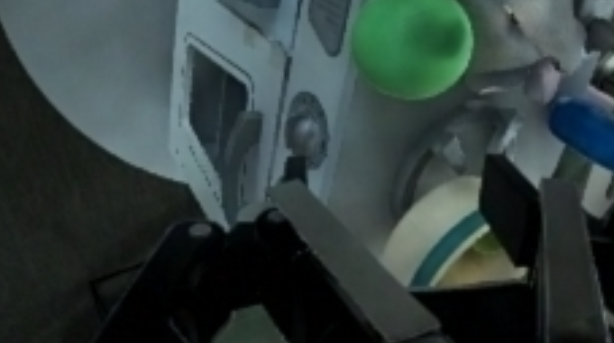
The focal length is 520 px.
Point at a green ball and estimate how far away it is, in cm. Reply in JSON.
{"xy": [404, 39], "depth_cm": 25.4}
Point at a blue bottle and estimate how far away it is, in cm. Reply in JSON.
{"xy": [593, 139], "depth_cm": 41.9}
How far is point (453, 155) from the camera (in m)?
0.37
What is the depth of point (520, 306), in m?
0.09
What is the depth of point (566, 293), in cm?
8.0
